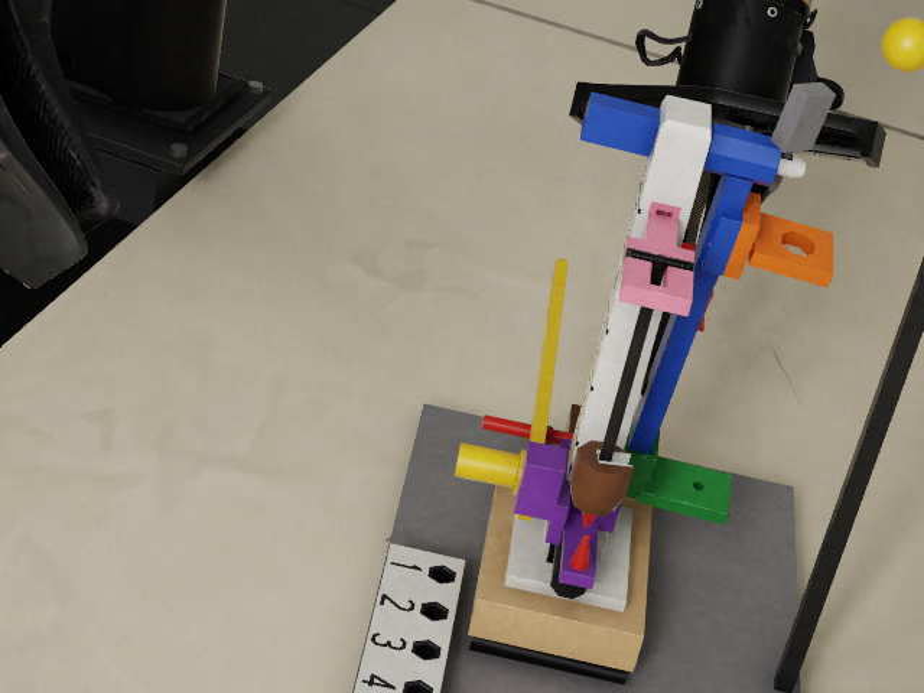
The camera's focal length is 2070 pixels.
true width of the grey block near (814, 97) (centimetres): 1.7
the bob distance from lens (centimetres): 81.6
